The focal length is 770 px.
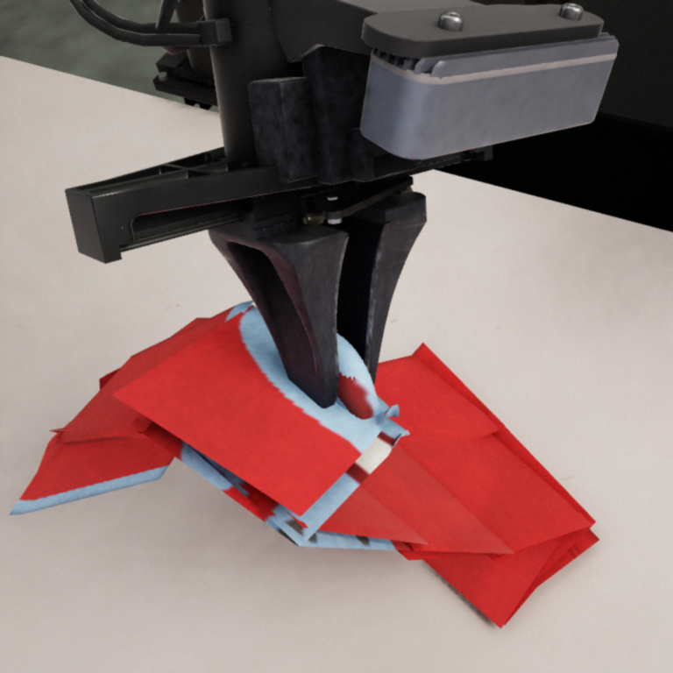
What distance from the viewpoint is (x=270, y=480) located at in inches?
10.09

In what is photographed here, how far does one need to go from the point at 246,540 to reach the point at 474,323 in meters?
0.227

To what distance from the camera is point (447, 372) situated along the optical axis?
504 mm

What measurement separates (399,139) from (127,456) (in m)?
0.273

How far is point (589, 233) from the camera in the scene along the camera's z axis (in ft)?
2.010

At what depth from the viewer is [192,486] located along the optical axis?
53.3 centimetres

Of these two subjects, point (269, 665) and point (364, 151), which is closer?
point (364, 151)

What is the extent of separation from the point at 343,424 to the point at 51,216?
53.2 cm

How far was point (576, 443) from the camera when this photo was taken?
0.511 metres

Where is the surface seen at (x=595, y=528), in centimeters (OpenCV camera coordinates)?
(15.9, 11.8, 47.6)

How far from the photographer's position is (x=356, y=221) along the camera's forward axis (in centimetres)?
26.7

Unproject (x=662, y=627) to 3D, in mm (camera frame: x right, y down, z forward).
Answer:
(185, 165, 438)

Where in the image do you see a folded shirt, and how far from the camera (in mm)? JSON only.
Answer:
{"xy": [207, 394], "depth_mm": 287}

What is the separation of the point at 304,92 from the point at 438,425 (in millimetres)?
276

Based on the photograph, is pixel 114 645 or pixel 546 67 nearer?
pixel 546 67

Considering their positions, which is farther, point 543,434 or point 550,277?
point 550,277

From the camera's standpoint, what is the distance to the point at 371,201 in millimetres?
246

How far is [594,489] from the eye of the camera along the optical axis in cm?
49.1
